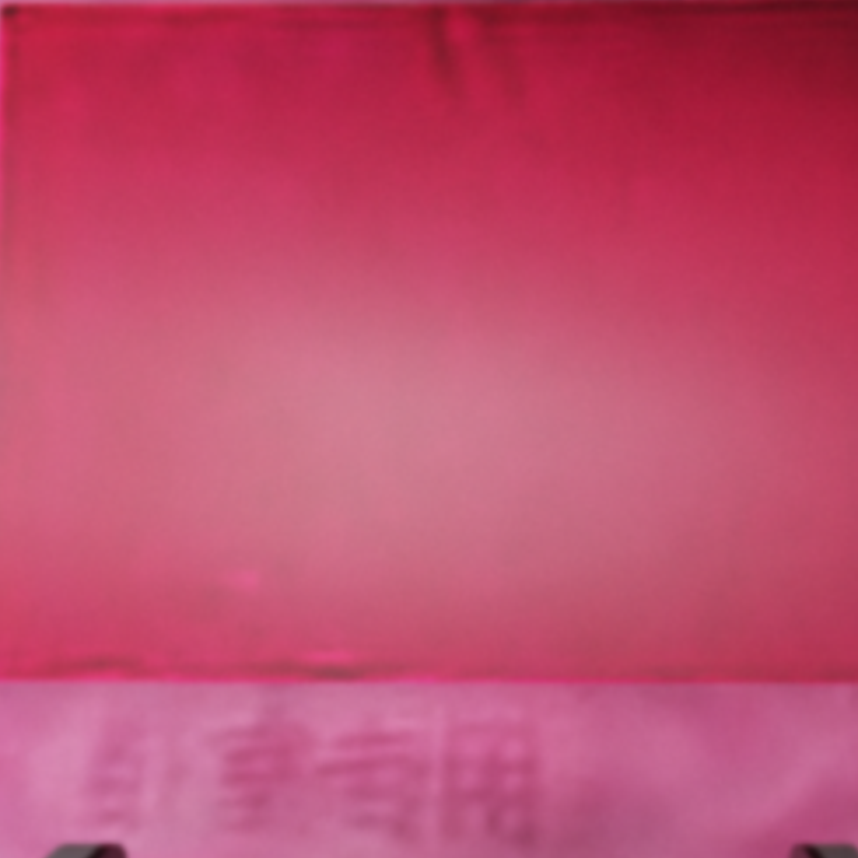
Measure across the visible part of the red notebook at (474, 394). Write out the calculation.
Physical size ≈ 15.5 cm
Endpoints: (474, 4), (474, 682)
Apparent size = 682 - 4 = 678 px
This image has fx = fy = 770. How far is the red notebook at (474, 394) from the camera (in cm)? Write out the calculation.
Distance = focal length * physical size / apparent size = 770 * 15.5 / 678 = 17.6 cm
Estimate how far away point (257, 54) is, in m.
0.179
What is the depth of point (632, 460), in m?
0.170
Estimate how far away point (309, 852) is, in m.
0.169
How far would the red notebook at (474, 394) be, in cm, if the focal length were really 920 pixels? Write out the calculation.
Distance = focal length * physical size / apparent size = 920 * 15.5 / 678 = 21.0 cm
